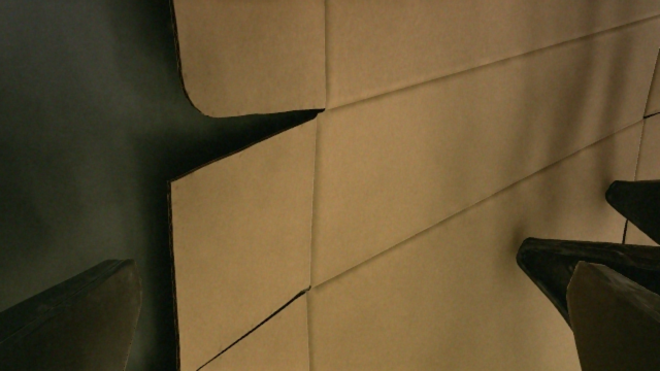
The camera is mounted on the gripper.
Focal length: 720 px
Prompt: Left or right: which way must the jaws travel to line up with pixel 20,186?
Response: Left

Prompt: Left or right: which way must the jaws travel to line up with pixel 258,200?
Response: Left

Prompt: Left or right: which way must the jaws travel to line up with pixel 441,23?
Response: Right

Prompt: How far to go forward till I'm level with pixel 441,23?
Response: ~11.2 centimetres

